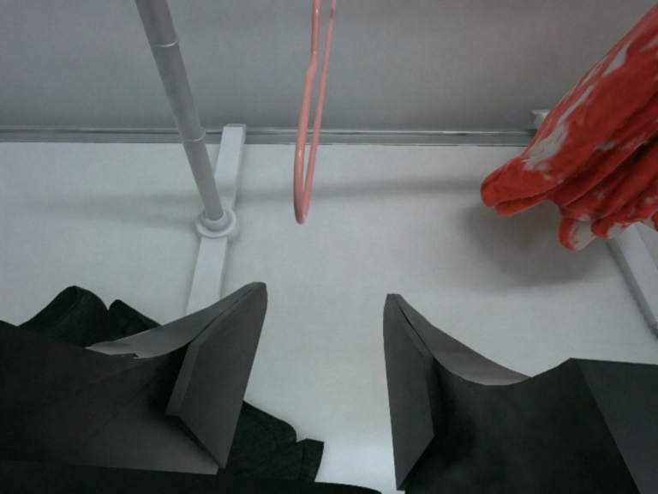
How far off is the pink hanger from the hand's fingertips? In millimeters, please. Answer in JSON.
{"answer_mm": 49}
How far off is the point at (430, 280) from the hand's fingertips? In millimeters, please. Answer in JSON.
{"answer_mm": 335}
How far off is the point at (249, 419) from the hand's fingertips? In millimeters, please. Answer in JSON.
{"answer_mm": 280}
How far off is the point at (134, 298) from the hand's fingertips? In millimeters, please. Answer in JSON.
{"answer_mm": 376}
